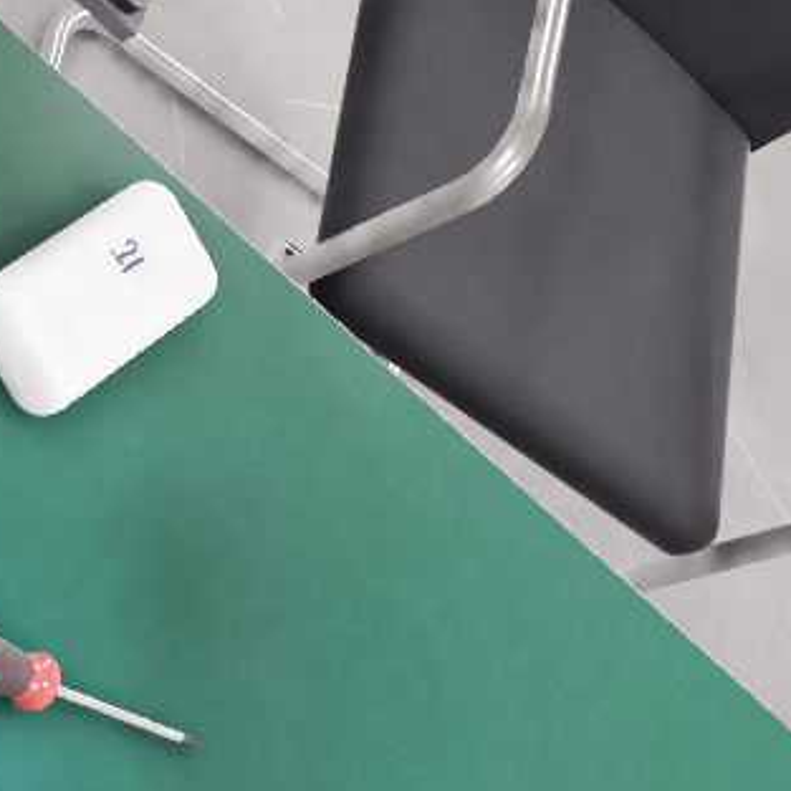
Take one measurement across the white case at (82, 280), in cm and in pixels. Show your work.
True size ≈ 7.0 cm
Opposite edges: (53, 237), (132, 355)
Apparent size = √((132 - 53)² + (355 - 237)²) = 142 px
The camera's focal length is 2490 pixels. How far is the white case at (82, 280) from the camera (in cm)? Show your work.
Distance from the camera = focal length · true size / apparent size = 2490 · 7.0 / 142 = 122.7 cm
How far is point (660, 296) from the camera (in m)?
2.09
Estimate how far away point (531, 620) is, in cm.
141.1
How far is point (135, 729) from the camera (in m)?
1.19
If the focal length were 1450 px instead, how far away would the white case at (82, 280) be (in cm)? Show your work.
Distance from the camera = focal length · true size / apparent size = 1450 · 7.0 / 142 = 71.5 cm
